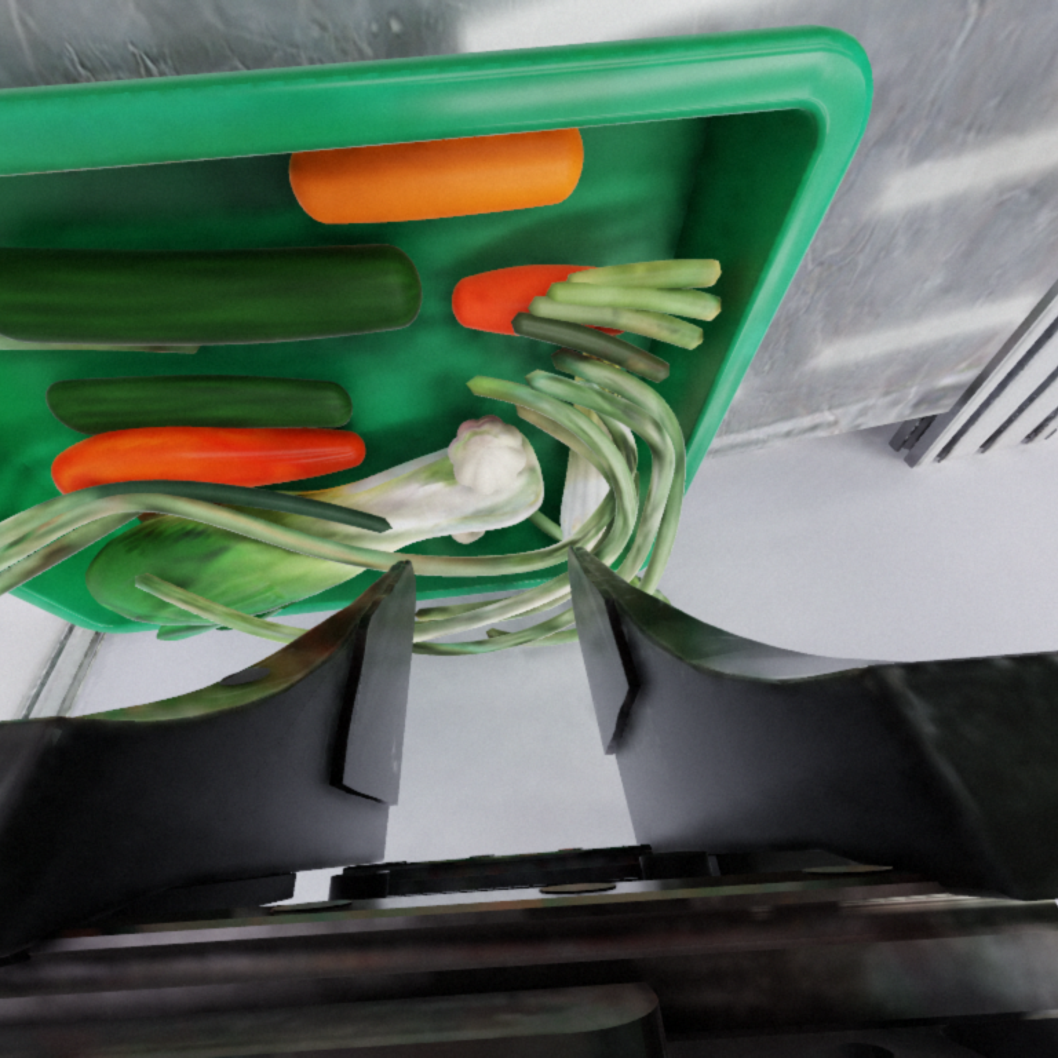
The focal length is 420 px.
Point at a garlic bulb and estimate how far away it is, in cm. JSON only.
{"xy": [486, 440], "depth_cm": 18.1}
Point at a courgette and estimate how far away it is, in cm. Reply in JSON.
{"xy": [68, 405], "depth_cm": 18.8}
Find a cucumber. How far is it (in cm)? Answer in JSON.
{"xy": [343, 278], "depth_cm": 15.1}
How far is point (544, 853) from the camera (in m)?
0.091
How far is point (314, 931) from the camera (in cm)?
2.7
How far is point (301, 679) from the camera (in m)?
0.065
